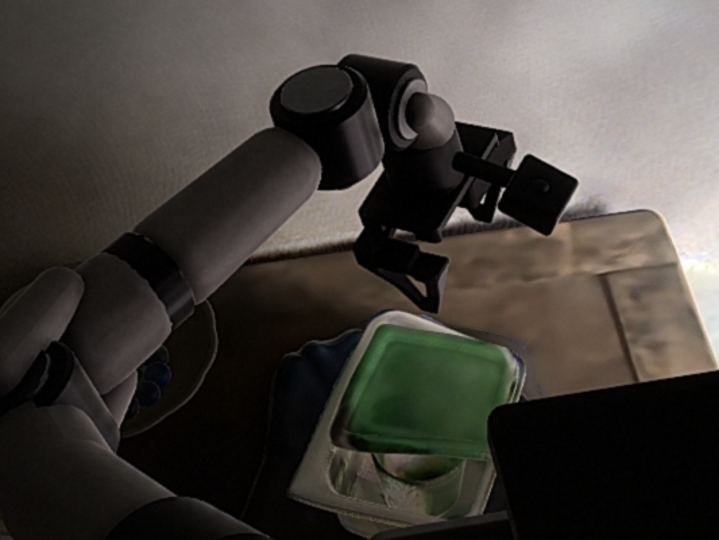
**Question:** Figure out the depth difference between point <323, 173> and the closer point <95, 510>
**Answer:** 11.3 inches

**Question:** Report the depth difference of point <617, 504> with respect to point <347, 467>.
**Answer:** -38.5 inches

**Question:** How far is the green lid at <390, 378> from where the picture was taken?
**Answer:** 61.1 inches

